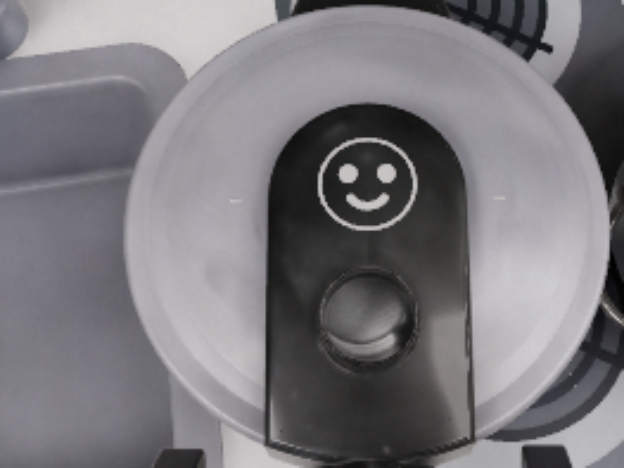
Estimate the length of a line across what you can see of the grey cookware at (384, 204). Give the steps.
Physical span: about 12.9 cm
Edge pixels: (243, 434), (490, 35)
Apparent span = sqrt((490 - 243)^2 + (434 - 35)^2) = 469 px
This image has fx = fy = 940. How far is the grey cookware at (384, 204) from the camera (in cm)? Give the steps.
Depth = focal length * physical span / apparent span = 940 * 12.9 / 469 = 25.9 cm
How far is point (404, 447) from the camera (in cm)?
21.9
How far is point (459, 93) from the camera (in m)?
0.26
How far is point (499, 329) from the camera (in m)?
0.24
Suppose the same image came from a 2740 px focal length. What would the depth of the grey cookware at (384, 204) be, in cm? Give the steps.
Depth = focal length * physical span / apparent span = 2740 * 12.9 / 469 = 75.4 cm
